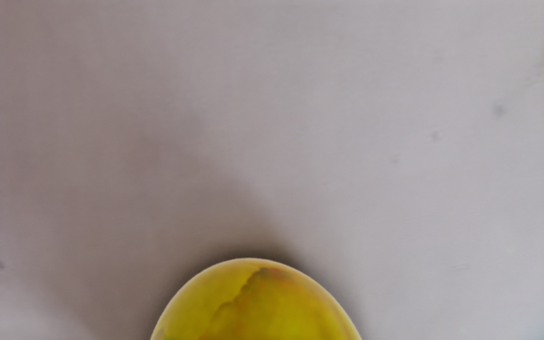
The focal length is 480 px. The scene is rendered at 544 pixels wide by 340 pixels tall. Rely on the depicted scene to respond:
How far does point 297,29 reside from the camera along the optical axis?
74mm

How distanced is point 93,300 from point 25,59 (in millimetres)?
45

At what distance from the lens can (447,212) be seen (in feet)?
0.285

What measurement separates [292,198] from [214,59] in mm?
27

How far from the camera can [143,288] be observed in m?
0.090

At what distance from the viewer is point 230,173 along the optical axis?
0.269 feet

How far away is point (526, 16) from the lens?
0.075 meters

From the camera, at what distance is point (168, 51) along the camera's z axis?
0.074m

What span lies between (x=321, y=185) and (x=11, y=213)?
0.054m

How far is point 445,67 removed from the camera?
0.077 metres

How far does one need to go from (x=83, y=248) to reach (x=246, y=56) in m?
0.045

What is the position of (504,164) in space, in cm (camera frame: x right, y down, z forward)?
(4.1, -0.1, 8.4)

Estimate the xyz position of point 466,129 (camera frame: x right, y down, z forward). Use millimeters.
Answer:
(33, -7, 81)

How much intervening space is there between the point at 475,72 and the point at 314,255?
0.138ft

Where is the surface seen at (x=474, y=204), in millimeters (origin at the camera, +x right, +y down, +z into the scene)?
(36, 6, 86)

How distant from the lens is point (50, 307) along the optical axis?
90 millimetres

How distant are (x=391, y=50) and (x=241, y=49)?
0.024m

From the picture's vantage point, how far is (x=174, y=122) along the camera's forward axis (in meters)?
0.078
